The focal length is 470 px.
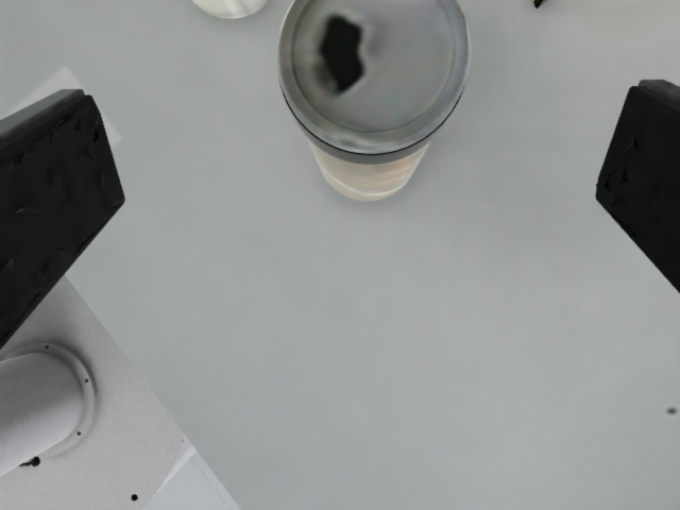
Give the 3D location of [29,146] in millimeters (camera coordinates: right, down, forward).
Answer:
(-46, -16, 69)

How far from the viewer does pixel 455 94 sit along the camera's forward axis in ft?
0.438

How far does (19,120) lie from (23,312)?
0.029 meters

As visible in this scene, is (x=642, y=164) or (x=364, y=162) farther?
(x=364, y=162)

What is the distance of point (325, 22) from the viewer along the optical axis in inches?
5.40

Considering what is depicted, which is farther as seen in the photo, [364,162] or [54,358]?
[54,358]

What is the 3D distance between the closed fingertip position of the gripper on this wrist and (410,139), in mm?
50

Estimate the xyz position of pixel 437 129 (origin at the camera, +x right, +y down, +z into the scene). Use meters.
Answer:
(0.029, -0.037, 0.140)

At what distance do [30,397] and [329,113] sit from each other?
2.431 ft

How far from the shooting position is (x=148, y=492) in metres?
0.794

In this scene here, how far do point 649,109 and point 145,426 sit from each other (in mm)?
873

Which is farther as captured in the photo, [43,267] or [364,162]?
[364,162]

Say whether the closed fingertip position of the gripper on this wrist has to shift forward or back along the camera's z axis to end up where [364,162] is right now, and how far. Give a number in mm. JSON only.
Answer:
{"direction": "forward", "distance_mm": 60}

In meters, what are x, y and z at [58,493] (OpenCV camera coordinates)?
(-0.481, 0.408, 0.803)

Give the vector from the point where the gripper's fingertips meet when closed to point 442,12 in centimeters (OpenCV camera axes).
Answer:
(2.7, -4.9, 4.5)

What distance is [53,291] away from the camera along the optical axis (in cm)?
81.0

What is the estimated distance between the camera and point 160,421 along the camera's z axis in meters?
0.795

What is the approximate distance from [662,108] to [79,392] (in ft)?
2.926

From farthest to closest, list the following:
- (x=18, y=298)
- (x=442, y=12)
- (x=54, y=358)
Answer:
(x=54, y=358) → (x=442, y=12) → (x=18, y=298)

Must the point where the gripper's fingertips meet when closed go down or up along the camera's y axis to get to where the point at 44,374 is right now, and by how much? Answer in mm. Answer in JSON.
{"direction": "down", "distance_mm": 206}

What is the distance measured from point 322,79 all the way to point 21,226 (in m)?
0.093

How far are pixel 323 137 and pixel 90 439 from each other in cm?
86.0

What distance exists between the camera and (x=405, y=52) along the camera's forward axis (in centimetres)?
13.5

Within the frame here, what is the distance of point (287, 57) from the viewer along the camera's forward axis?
13.7 centimetres

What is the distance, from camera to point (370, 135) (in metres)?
0.135

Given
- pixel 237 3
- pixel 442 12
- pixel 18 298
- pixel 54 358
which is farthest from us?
pixel 54 358

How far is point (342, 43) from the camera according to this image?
137 millimetres
